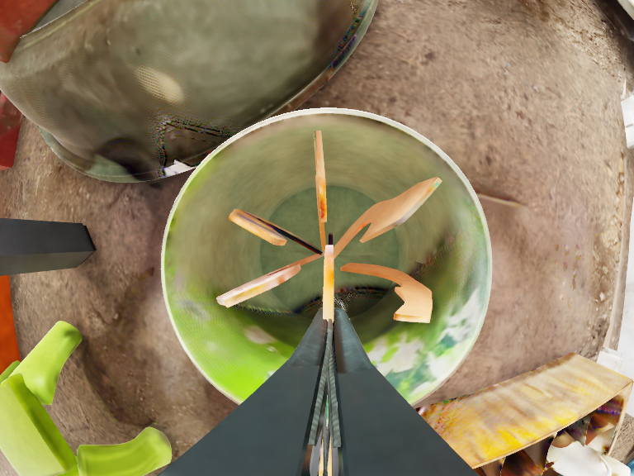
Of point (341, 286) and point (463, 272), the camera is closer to point (463, 272).
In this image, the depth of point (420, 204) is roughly 0.144 meters.
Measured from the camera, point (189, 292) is 0.153 meters away.
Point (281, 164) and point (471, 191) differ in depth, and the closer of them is point (471, 191).
